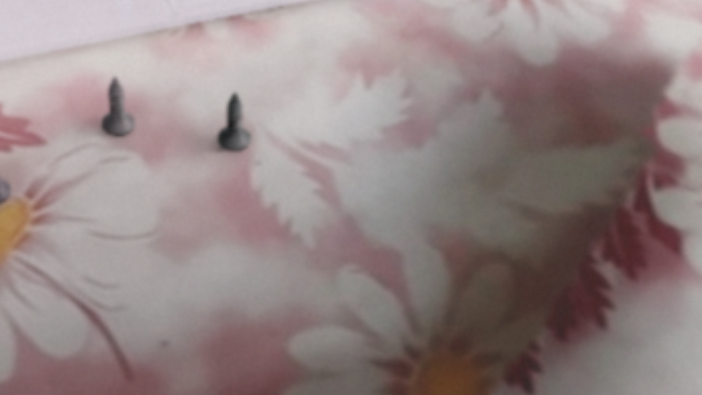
[request] Quick sanity check: the spot at <506, 1> more than 0.48m out from the camera?
(A) Yes
(B) No
[reply] B
[request] Can you see whether the spot at <644, 143> or the spot at <309, 339> is farther from the camera?
(A) the spot at <309, 339>
(B) the spot at <644, 143>
[reply] B
[request] i need the depth for the spot at <289, 31>
(A) 0.37m
(B) 0.17m
(C) 0.08m
(D) 0.78m
[reply] A
[request] Tell me how far into the scene the spot at <87, 327> sits, measured from the camera.
(A) 0.47m
(B) 0.30m
[reply] B
